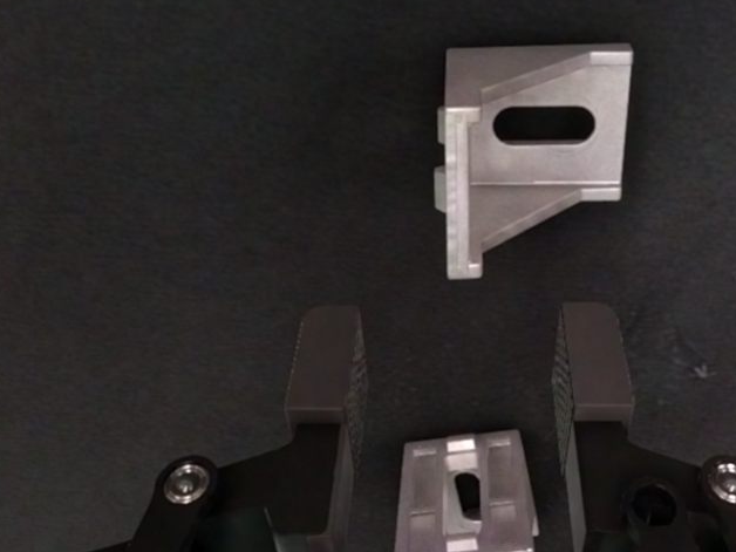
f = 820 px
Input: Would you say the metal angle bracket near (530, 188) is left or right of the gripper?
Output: Pretty sure it's right.
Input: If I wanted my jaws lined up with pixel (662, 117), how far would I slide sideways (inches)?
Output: Should be 2 in right.
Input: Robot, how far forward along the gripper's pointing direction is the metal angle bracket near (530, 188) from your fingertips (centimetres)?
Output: 6 cm forward.
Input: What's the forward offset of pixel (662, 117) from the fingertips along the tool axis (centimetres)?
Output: Pixel (662, 117): 8 cm.
